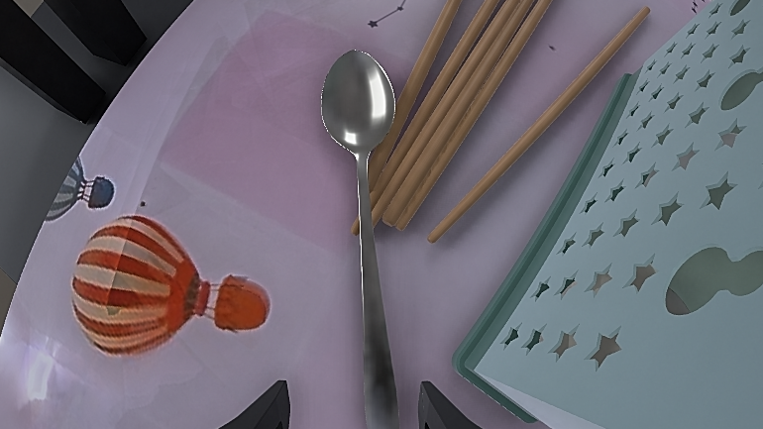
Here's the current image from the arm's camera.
What is the depth gap between the gripper fingertips and the chopstick located at (x=410, y=86), along the approach direction only? -> Roughly 7.5 centimeters.
In the wrist view, how should the gripper be shifted to sit in line with the spot at pixel (x=349, y=92)? -> 0.3 centimeters left and 9.8 centimeters up.
Determine how far the end effector tips are from the single wooden chopstick located at (x=533, y=130). -> Roughly 13.7 centimeters.
what's the in-plane offset to the small metal teaspoon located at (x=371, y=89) from the tool tip's line -> Approximately 0.7 centimeters right and 10.0 centimeters up.
how far in front of the tool tip is the small metal teaspoon, along the approach -> 7.5 centimeters ahead.
Lateral offset direction of the spot at pixel (x=410, y=214) relative to the TCP: left or right? -> That's right.
Distance of the spot at pixel (x=622, y=151) from the gripper fingertips? -> Looks like 13.5 centimeters.
In the direction the gripper is pointing, how far off is the spot at pixel (x=410, y=214)? -> Roughly 4.7 centimeters ahead of the tips.
